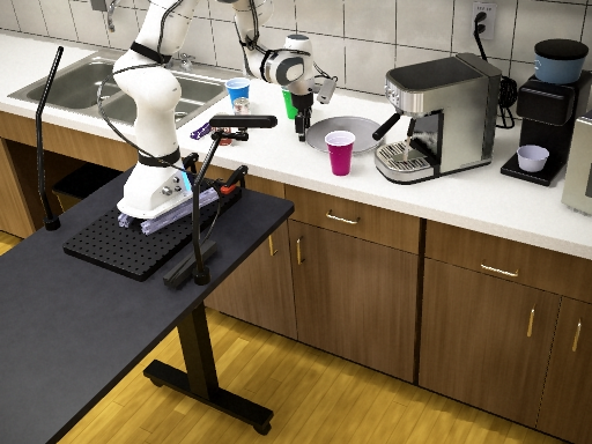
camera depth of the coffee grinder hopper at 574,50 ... 6ft
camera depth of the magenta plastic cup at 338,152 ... 7ft
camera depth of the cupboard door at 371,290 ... 7ft
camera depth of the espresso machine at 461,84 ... 6ft
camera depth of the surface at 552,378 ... 7ft
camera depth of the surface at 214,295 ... 9ft
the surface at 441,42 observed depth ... 8ft
